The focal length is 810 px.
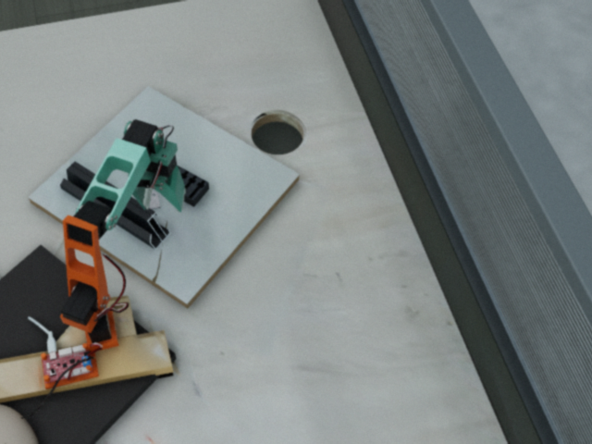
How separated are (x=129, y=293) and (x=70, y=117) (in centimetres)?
32.7

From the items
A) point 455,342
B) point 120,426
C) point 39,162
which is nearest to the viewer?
point 120,426

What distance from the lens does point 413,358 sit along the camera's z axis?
105.3 centimetres

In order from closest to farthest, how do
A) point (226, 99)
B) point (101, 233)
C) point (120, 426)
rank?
1. point (101, 233)
2. point (120, 426)
3. point (226, 99)

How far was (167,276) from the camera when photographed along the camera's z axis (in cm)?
108.7

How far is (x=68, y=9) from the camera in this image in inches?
95.71

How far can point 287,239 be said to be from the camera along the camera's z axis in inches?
45.03

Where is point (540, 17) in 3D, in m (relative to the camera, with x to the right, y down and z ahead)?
(0.425, -0.356, 1.410)

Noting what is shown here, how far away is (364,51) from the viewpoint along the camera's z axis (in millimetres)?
1201

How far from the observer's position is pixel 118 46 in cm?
133.2

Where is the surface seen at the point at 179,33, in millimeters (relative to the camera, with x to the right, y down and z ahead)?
(-195, -316, 1354)

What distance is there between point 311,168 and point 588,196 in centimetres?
41.4

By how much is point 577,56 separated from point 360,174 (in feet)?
1.491

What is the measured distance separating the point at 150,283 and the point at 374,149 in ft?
1.308

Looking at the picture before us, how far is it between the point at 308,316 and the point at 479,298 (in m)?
0.230

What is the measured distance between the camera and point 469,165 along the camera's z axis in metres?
0.970

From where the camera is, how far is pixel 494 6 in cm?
142.1

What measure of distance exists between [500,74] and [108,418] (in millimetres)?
606

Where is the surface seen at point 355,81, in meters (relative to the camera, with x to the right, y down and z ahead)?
(0.095, -0.224, 1.293)

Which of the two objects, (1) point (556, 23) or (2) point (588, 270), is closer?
(2) point (588, 270)

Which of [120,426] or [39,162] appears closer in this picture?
[120,426]

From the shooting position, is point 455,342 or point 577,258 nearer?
point 577,258

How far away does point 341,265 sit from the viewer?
1.125m
